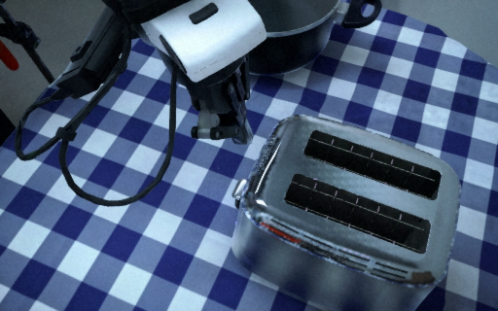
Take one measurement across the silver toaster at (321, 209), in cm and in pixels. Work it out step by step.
Physical size ≈ 25.7 cm
Edges: (238, 180), (451, 256)
Apparent size = √((451 − 238)² + (256 − 180)²) = 226 px
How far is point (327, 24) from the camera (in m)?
0.684
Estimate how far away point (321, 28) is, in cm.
67.5
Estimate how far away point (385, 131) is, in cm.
68.2
